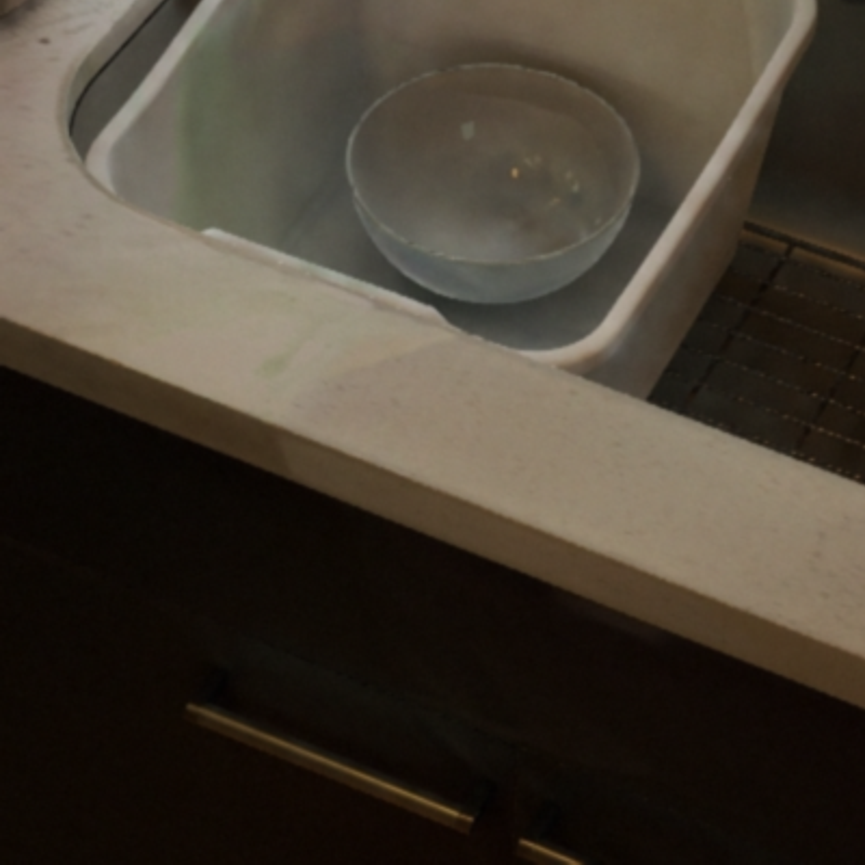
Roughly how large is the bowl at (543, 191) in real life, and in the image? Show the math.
True size ≈ 16.7 cm
Edge pixels: (348, 183), (637, 183)
Size in pixels = 637 − 348 = 289 px
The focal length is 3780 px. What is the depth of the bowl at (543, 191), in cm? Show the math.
Distance from the camera = focal length × true size / size in pixels = 3780 × 16.7 / 289 = 218.4 cm
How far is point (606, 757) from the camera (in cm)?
191.5
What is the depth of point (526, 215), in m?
2.247
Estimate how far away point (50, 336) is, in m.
1.862
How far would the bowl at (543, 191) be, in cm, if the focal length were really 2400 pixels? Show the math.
Distance from the camera = focal length × true size / size in pixels = 2400 × 16.7 / 289 = 138.7 cm
